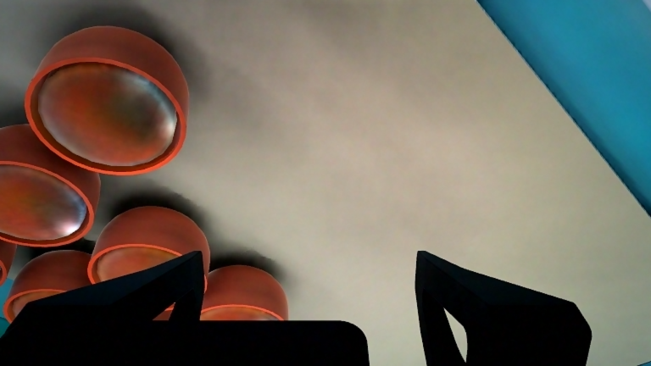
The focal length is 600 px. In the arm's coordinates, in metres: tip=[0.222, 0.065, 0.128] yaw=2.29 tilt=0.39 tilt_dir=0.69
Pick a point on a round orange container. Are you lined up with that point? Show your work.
Round orange container: at (128, 130)
Spot straight below the gripper: (315, 107)
Error right in the image ≈ -0.068 m
Error up in the image ≈ 0.017 m (measured parallel to the ground, though from here the point appears below the landing spot)
Image right, in the arm's axes = (cos(yaw), sin(yaw)) = (cos(2.29), sin(2.29)) = (-0.659, 0.752)
Image up, in the arm's axes = (-sin(yaw), cos(yaw)) = (-0.752, -0.659)
Move = error right × image right + error up × image up = -0.068 × (-0.659, 0.752) + 0.017 × (-0.752, -0.659) = (0.032, -0.062) m
New position = tip + move = (0.222, 0.065) + (0.032, -0.062) = (0.254, 0.003) m
Distance to move = √(0.032² + (-0.062)²) = 0.070 m
Lined up (within 0.02 m)? 0.070 ≥ 0.02, so no
